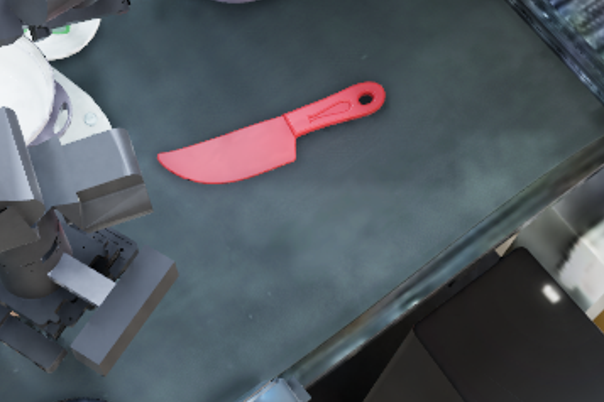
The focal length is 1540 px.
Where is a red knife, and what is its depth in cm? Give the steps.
Position in the image: (251, 161)
Edges: (177, 175), (383, 102)
Apparent size = sqrt((383 - 177)**2 + (175 - 102)**2) = 219 px
True size ~ 18.9 cm
Distance from the camera = focal length * true size / apparent size = 1540 * 18.9 / 219 = 132.9 cm
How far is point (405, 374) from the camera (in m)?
1.60
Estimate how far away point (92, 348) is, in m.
1.04
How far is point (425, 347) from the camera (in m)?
1.52
